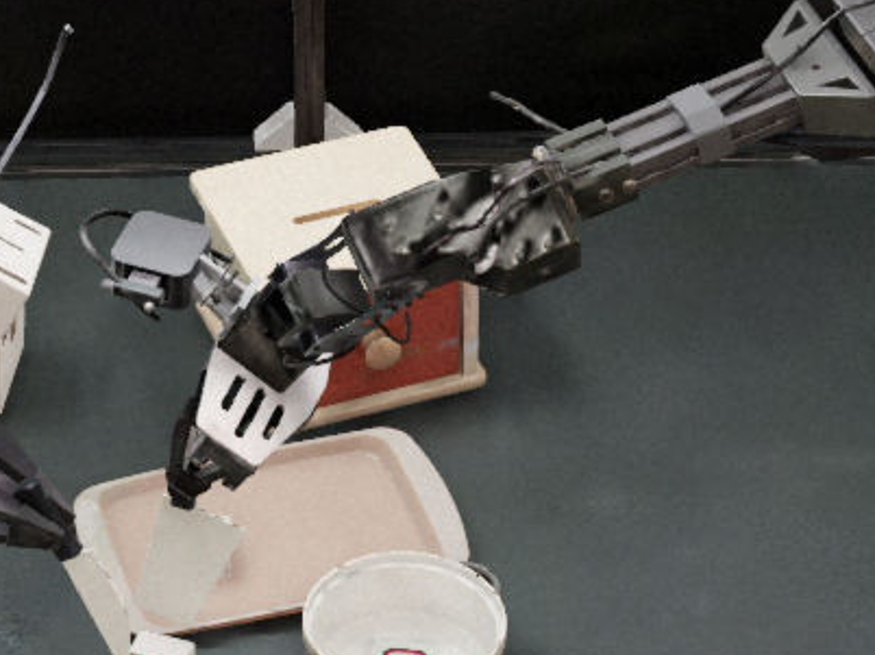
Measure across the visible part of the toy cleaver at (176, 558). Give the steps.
True size ≈ 4.5 cm
Edge pixels: (150, 544), (217, 582)
Size in the image = sqrt((217 - 150)^2 + (582 - 544)^2) = 77 px
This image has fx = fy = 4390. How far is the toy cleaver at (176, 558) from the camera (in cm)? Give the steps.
Depth = focal length * true size / size in the image = 4390 * 4.5 / 77 = 256.6 cm
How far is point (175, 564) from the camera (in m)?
2.571
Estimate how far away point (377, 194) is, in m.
2.812
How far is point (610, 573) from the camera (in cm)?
269.1
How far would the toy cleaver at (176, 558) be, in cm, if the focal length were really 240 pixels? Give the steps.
Depth = focal length * true size / size in the image = 240 * 4.5 / 77 = 14.0 cm
